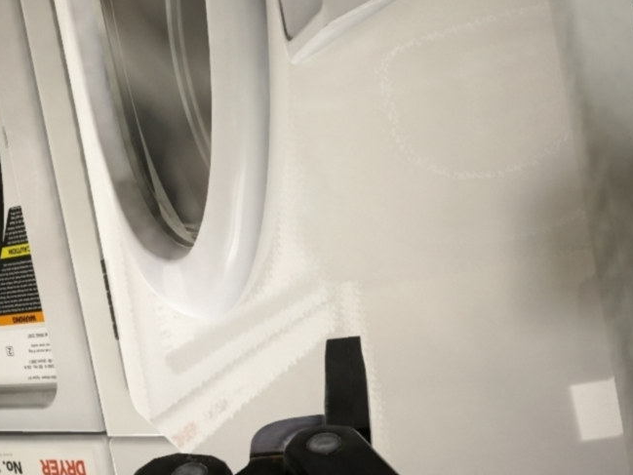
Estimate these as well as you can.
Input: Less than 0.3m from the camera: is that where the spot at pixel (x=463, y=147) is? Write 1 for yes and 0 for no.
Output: 1
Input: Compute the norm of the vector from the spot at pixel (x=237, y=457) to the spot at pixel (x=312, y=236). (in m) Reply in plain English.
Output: The distance from the spot at pixel (x=237, y=457) to the spot at pixel (x=312, y=236) is 0.17m.
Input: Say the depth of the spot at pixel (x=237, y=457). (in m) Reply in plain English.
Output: From where the picture was taken, the spot at pixel (x=237, y=457) is about 0.39m away.
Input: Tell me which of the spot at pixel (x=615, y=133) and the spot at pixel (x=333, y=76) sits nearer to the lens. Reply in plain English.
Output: Measured from the camera, the closer of the spot at pixel (x=615, y=133) and the spot at pixel (x=333, y=76) is the spot at pixel (x=615, y=133).
